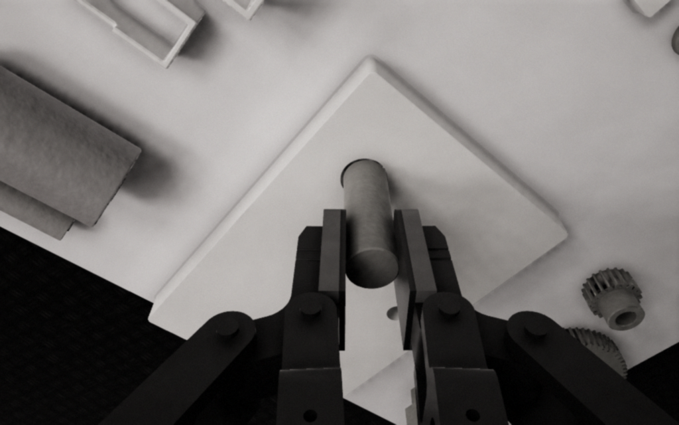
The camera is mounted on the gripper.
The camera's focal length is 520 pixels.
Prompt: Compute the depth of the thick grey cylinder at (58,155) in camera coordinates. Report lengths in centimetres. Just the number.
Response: 16.5

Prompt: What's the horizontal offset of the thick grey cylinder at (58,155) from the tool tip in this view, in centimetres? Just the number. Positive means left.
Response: +9.8

